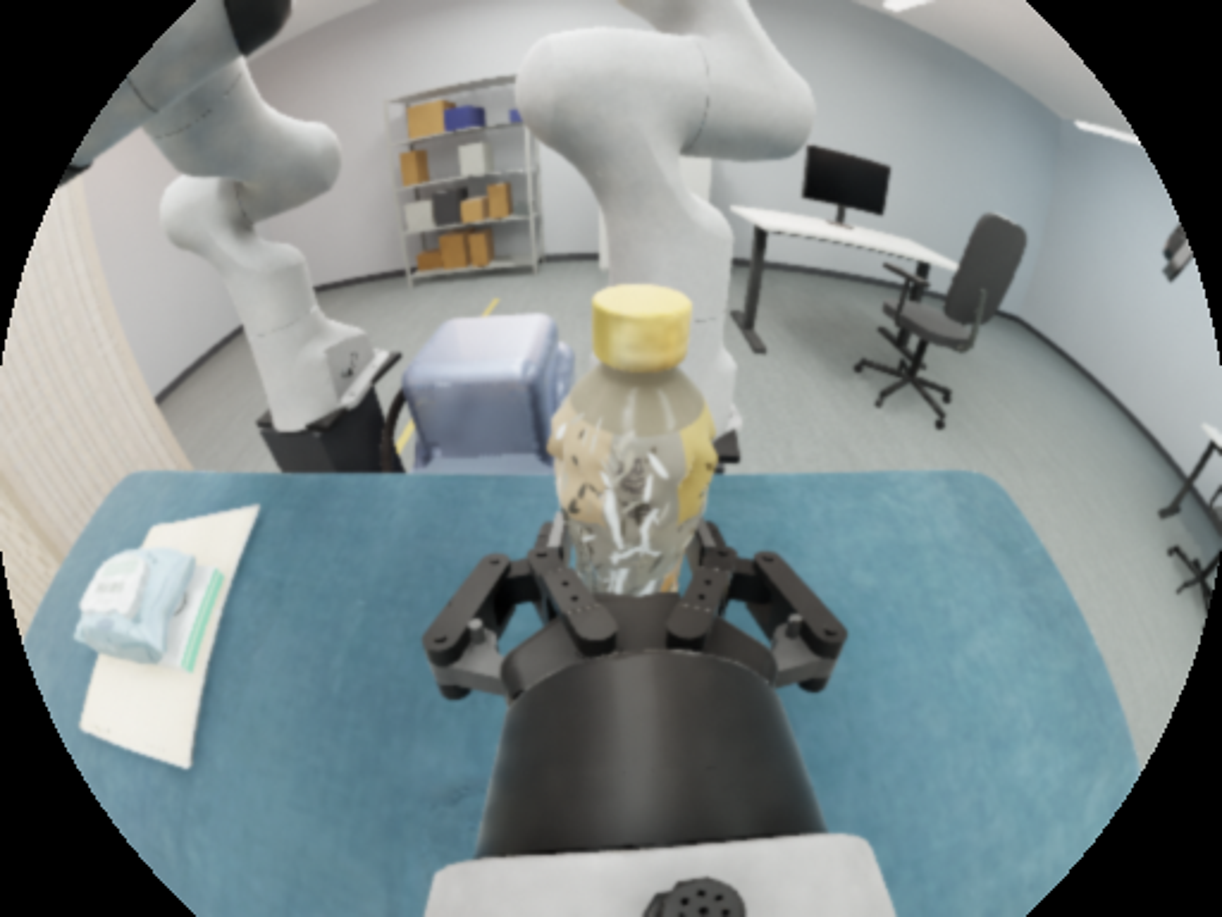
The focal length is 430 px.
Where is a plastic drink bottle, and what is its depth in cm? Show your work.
Pixel: (640, 531)
Opposite edges: (556, 475), (708, 484)
Size in the image = √((708 − 556)² + (484 − 475)²) = 152 px
True size ≈ 5.5 cm
Depth = focal length × true size ÷ size in the image = 430 × 5.5 ÷ 152 = 15.6 cm
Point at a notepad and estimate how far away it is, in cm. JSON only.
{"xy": [199, 538], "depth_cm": 31.4}
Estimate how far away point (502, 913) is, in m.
0.03
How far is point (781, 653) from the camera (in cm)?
12.0
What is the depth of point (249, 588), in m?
0.29
